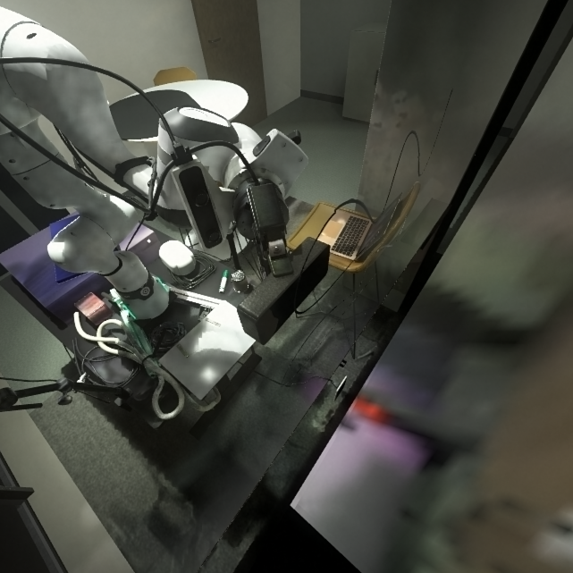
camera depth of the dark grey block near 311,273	0.31 meters
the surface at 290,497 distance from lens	1.33 meters
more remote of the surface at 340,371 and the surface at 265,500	The surface at 340,371
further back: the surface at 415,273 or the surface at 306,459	The surface at 415,273
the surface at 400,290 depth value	1.83 meters
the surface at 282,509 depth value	1.30 meters
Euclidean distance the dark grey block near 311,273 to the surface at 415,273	1.55 meters
